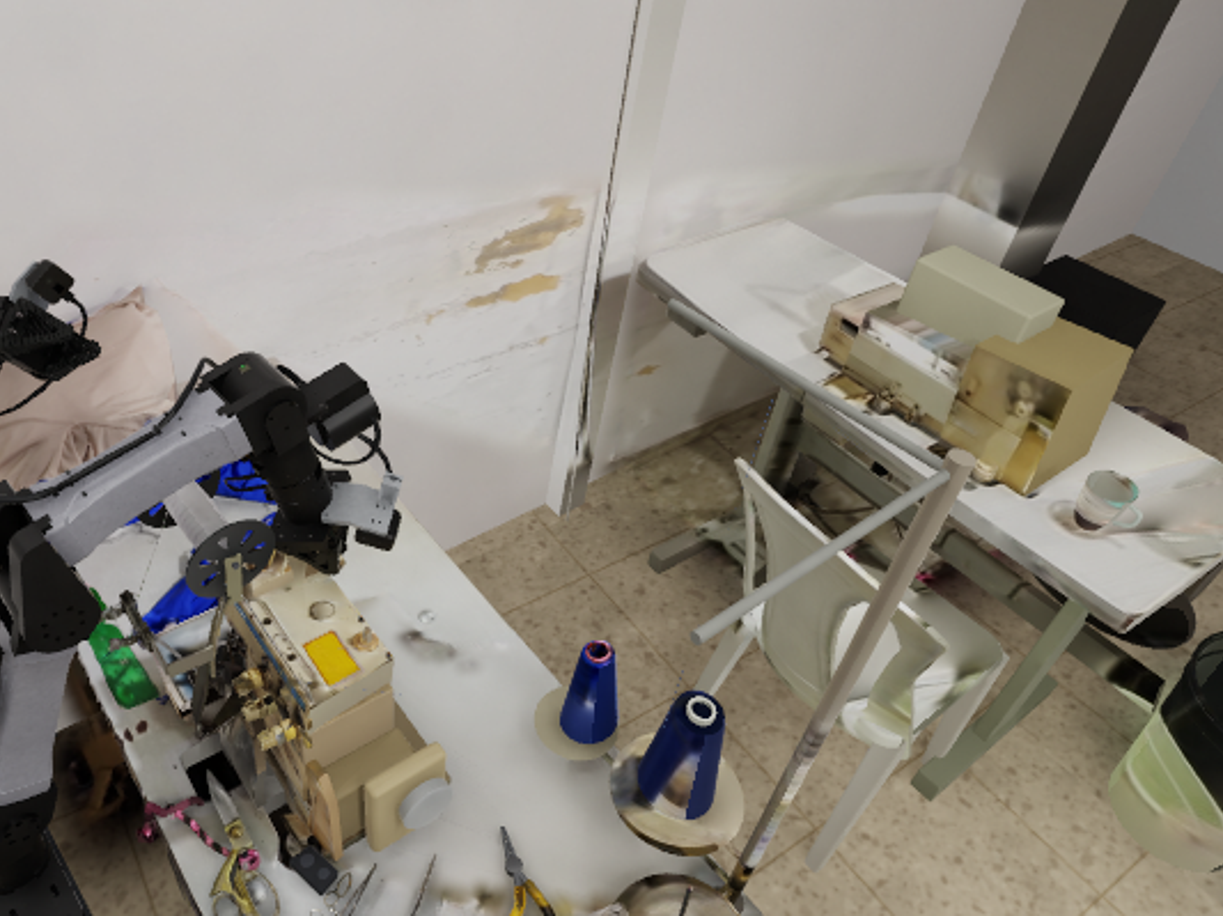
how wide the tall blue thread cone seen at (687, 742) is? Approximately 7.9 cm
